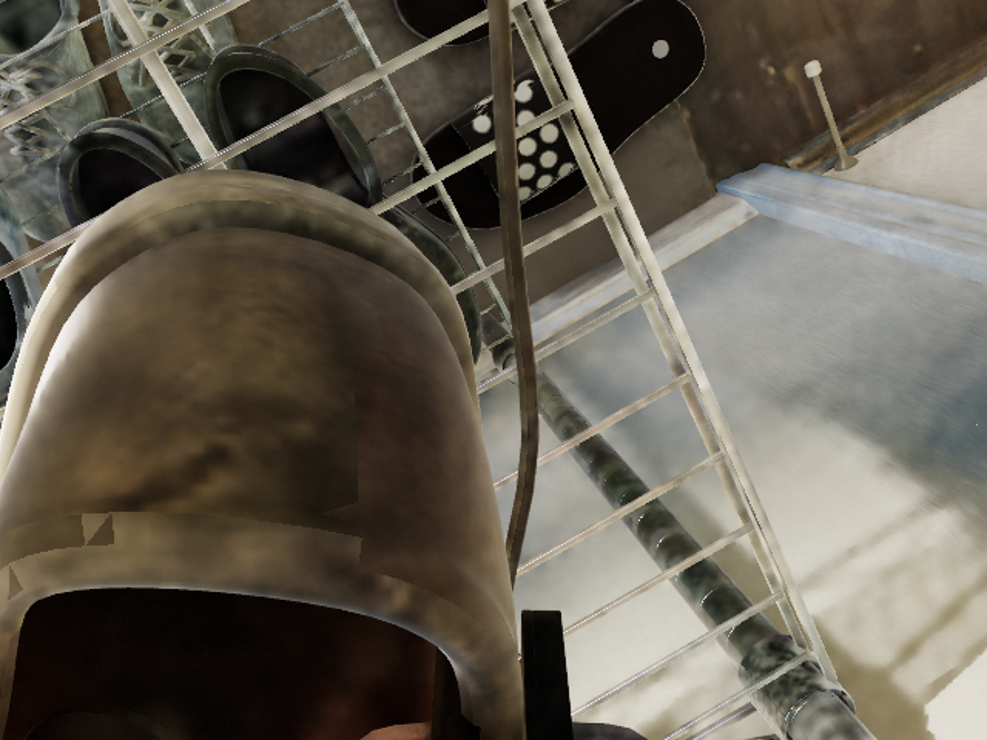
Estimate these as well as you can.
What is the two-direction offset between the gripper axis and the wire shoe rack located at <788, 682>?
About 4.2 inches right and 4.4 inches down.
